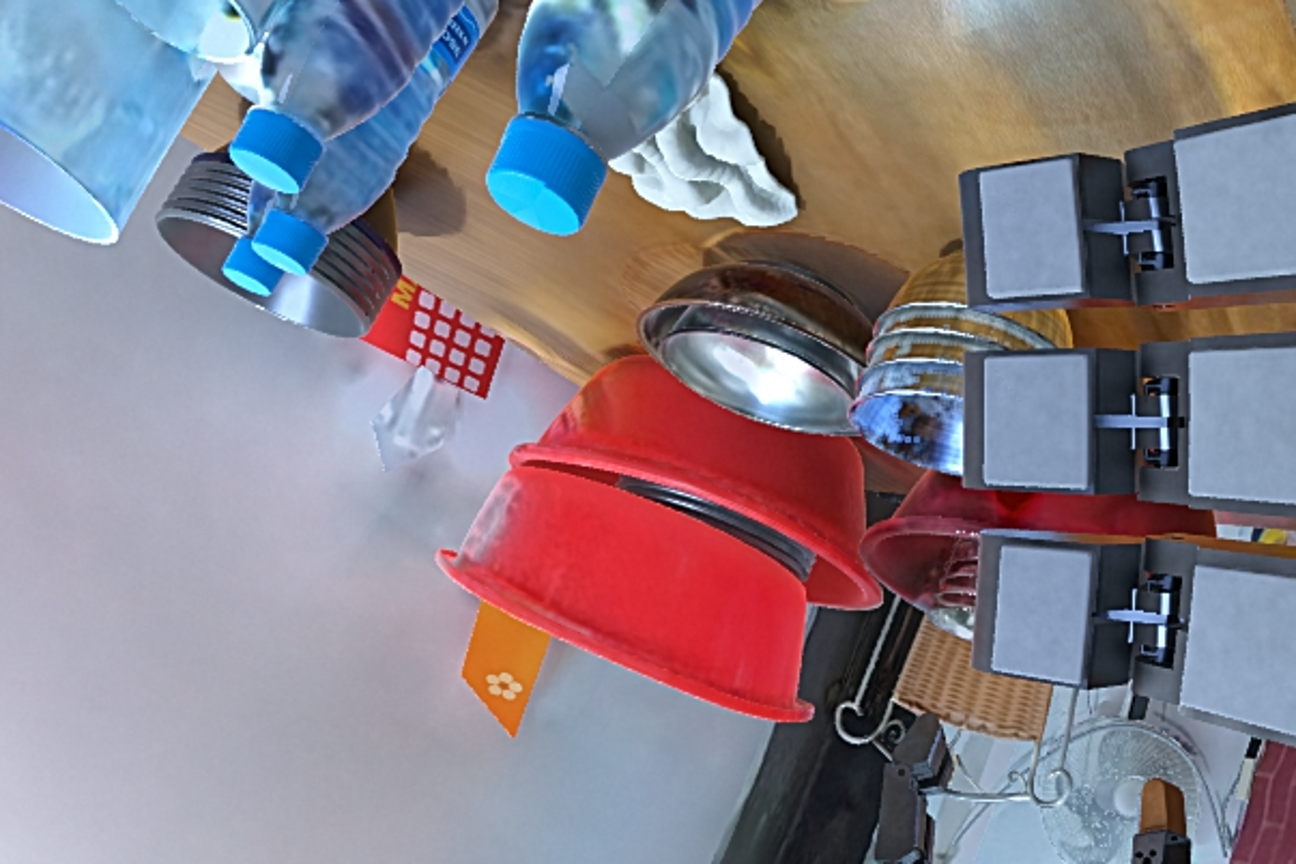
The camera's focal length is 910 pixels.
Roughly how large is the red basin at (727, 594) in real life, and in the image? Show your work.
True size ~ 32.0 cm
Opposite edges: (477, 514), (801, 653)
Size in pixels = sqrt((801 - 477)**2 + (653 - 514)**2) = 353 px
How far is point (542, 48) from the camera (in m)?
0.225
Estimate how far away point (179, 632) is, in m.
1.140
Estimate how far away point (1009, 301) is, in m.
0.168
